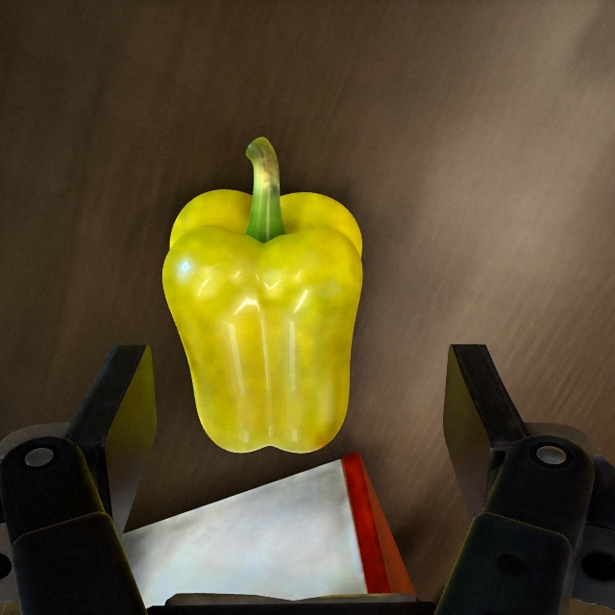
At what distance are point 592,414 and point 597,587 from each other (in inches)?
4.47

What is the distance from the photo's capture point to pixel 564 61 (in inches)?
6.84

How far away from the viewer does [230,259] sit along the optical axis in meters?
0.149

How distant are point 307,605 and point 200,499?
14.4 cm

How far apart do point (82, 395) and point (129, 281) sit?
1.52 inches

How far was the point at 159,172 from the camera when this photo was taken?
0.602 ft

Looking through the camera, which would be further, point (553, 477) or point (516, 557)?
point (553, 477)

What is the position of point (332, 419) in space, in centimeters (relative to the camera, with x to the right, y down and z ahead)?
(0.6, 2.6, 17.3)

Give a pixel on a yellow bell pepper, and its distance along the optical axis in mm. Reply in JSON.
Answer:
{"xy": [263, 305], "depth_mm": 150}

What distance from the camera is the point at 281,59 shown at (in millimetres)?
173

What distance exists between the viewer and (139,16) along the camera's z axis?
16.9 cm

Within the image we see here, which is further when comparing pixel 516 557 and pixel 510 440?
pixel 510 440

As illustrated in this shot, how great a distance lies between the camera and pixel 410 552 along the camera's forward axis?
23.4cm

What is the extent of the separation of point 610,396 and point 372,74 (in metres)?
0.114

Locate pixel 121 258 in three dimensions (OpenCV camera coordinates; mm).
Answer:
(-48, -13, 193)

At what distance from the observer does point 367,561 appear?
171 mm

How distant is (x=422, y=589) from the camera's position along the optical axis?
24.0cm

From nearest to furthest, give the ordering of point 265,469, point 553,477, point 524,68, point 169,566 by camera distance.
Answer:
point 553,477 < point 524,68 < point 169,566 < point 265,469
